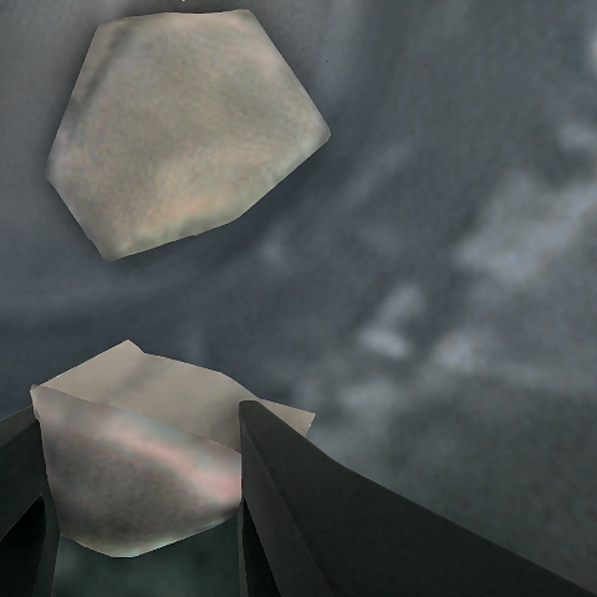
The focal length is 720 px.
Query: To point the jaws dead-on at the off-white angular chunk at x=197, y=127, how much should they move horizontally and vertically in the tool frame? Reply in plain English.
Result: 1 cm to the right and 4 cm up.
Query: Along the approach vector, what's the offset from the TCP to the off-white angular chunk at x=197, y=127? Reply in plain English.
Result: Around 4 cm to go.
